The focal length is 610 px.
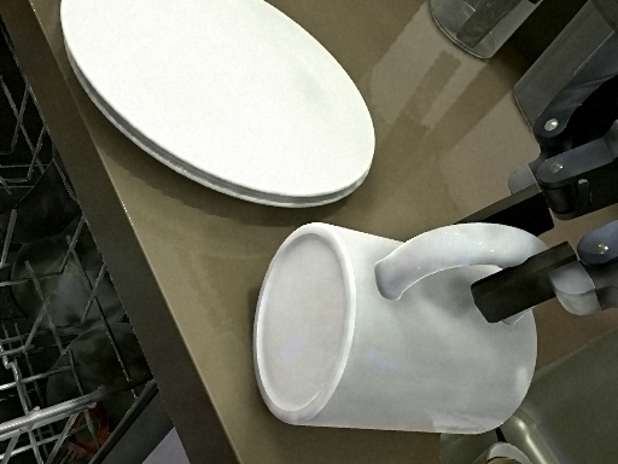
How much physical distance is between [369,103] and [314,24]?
96 millimetres

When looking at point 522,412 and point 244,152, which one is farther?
point 522,412

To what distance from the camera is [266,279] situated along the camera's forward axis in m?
0.28

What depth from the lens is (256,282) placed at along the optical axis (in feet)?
1.01

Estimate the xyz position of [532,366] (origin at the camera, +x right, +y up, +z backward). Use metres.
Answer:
(0.095, -0.057, -0.259)

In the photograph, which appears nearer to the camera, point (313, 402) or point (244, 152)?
point (313, 402)

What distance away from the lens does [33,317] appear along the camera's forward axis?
0.94 metres

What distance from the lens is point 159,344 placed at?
28.3cm

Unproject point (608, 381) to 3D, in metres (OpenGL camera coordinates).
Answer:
(0.298, -0.148, -0.607)

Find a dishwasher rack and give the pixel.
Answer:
(54, 206)

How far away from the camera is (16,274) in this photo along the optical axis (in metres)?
0.94

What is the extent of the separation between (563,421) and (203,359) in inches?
20.23

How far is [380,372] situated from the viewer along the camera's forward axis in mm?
223

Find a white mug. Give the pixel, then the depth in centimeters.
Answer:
[355,364], 21.7 centimeters

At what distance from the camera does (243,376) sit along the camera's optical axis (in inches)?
10.64

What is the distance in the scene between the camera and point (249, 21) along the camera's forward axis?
431mm

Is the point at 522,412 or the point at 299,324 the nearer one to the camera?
the point at 299,324

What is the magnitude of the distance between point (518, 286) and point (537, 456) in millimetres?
520

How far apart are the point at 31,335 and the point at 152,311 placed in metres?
0.31
